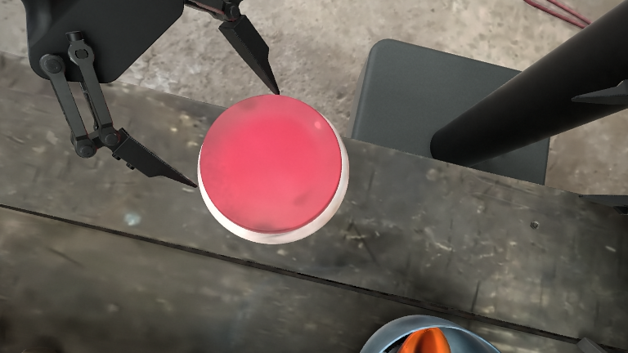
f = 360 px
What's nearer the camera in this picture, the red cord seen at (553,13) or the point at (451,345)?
point at (451,345)
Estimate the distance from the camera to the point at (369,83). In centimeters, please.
103.1
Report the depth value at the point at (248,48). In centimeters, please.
23.1
